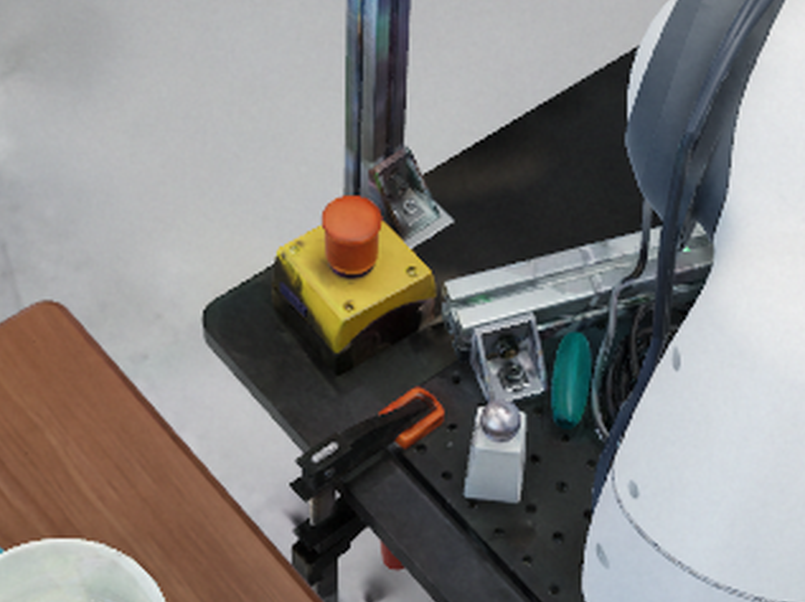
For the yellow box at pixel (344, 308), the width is 9cm.
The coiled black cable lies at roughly 134cm from the camera.
